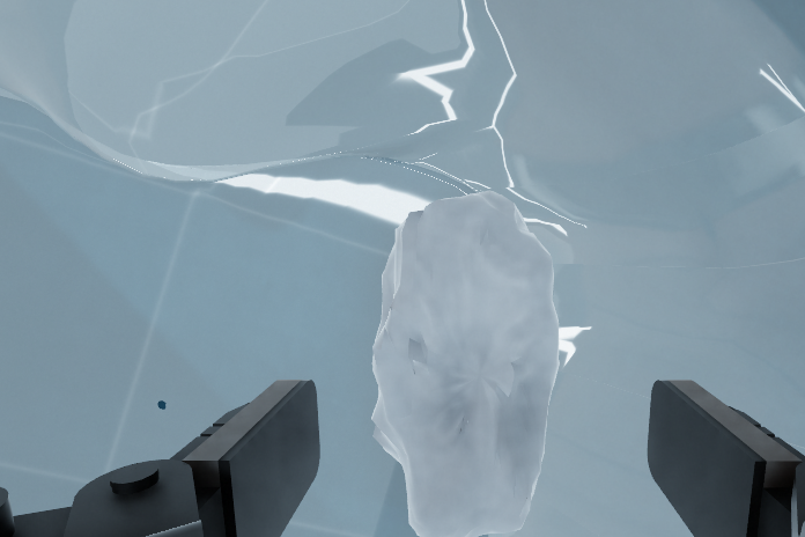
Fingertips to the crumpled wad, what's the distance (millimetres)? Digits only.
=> 12
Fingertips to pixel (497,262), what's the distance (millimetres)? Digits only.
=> 37
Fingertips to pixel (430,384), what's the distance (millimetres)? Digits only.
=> 15
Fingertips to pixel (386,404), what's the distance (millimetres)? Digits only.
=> 25
